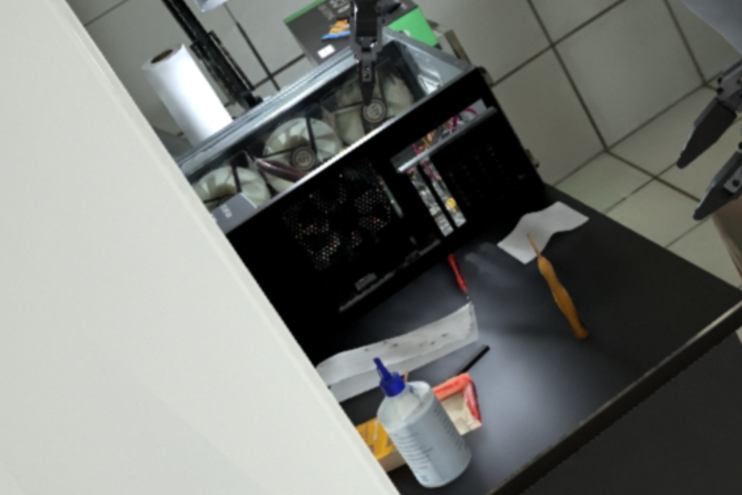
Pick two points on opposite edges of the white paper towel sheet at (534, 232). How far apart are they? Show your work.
Real size ≈ 9.6 cm
Edges: (507, 252), (570, 207)
Size in the image = √((570 − 507)² + (252 − 207)²) = 77 px
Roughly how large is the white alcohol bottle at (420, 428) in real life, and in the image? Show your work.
Real size ≈ 10.5 cm
Edges: (398, 394), (454, 479)
Size in the image = √((454 − 398)² + (479 − 394)²) = 102 px
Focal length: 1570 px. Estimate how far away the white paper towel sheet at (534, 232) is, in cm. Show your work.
Depth = focal length × real size / size in the image = 1570 × 9.6 / 77 = 195.7 cm
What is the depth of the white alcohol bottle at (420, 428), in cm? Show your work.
Depth = focal length × real size / size in the image = 1570 × 10.5 / 102 = 161.6 cm
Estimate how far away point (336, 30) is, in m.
2.372
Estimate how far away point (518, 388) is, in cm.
164.8
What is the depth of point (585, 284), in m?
1.764
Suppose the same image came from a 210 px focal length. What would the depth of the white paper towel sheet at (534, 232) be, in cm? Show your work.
Depth = focal length × real size / size in the image = 210 × 9.6 / 77 = 26.2 cm
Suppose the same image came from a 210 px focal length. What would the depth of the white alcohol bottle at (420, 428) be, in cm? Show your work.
Depth = focal length × real size / size in the image = 210 × 10.5 / 102 = 21.6 cm
